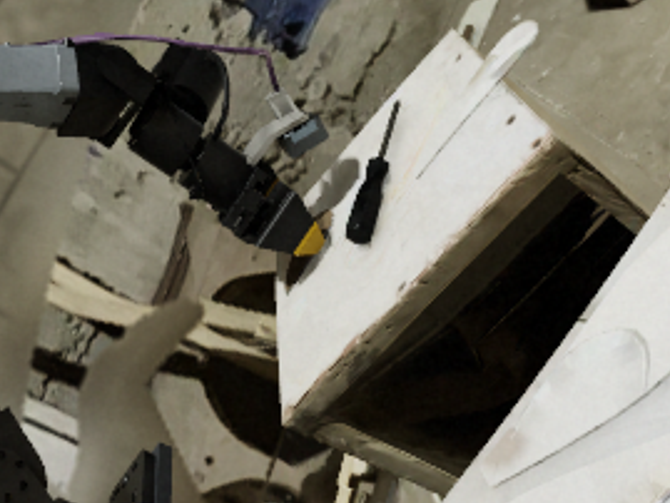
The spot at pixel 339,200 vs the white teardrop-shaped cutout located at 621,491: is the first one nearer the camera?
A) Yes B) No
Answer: B)
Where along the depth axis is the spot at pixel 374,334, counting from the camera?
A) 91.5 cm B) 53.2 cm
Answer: B)
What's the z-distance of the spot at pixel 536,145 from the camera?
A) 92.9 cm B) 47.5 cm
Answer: B)
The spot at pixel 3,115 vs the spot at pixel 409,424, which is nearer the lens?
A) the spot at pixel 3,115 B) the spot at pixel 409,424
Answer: A)
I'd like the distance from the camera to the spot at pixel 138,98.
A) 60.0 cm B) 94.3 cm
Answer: A)
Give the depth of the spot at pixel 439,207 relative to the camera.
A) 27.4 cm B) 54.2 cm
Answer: B)
